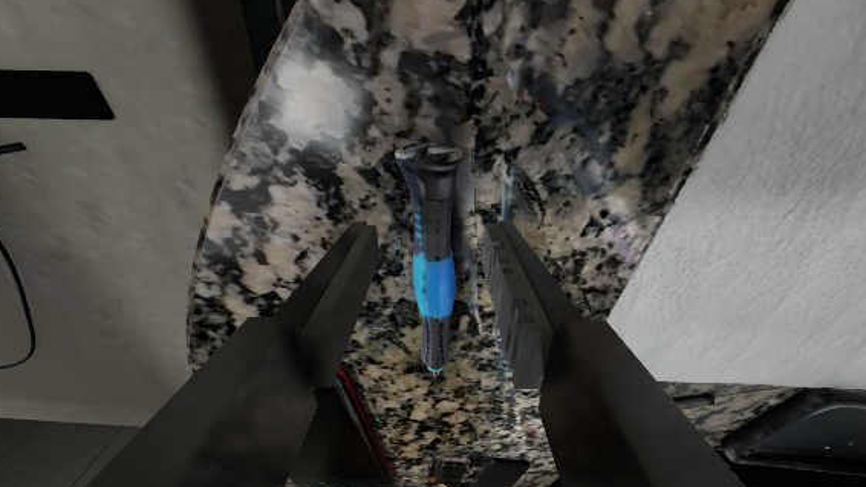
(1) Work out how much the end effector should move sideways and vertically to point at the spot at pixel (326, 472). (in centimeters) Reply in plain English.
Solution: You'd go 7.7 cm left and 20.1 cm down.
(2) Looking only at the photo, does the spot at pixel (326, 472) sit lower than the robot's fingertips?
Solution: Yes.
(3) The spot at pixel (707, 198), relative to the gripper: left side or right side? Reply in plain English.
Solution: Pretty sure it's right.
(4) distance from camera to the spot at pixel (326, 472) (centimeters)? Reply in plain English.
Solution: It's 21.1 cm away.
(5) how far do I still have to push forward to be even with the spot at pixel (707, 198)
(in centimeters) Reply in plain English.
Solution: About 1.5 cm along the axis.
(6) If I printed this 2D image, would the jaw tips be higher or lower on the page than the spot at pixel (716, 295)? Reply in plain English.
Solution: In the 2D image, the jaw tips appear higher than the spot at pixel (716, 295).
